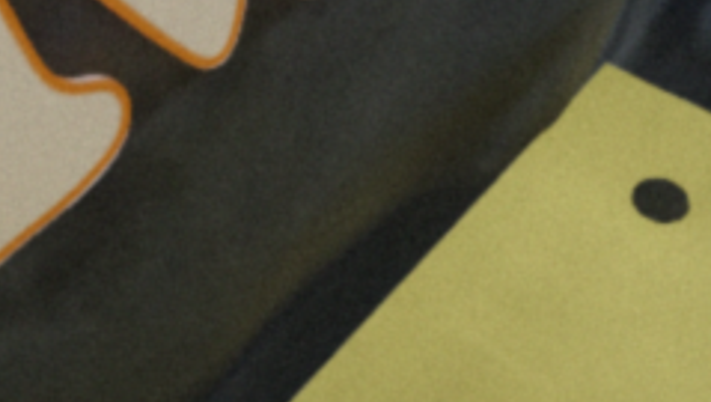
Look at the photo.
> How far is it from the spot at pixel (590, 123) over to the black round disc located at (661, 206)?
approx 5.3 inches
> Please estimate how far the spot at pixel (688, 397) lies from the spot at pixel (513, 221).
~9.3 inches
> Is the camera more than 20 inches away from the black round disc located at (661, 206)? Answer yes or no.
Yes.
> How far apart, point to point, are the spot at pixel (551, 293) and the spot at pixel (593, 233)?
Straight line: 3.3 inches.
> What is the depth value of the spot at pixel (513, 221)?
It's 29.7 inches away.
